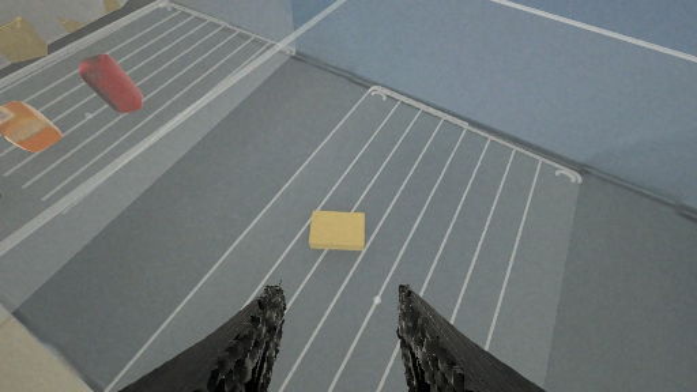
Operator: In terms of distance to the camera, which is greater: the spot at (429, 309) or the tan rectangular block at (321, 227)?
Robot: the tan rectangular block at (321, 227)
Operator: Please tell me the depth of the spot at (347, 245) as seen from the camera.
Robot: 146 mm
Operator: Which is closer: the spot at (248, 385), the spot at (358, 238)?
Robot: the spot at (248, 385)
Operator: how far is the tan rectangular block at (321, 227) from the spot at (429, 309) in real life
Robot: 85 mm
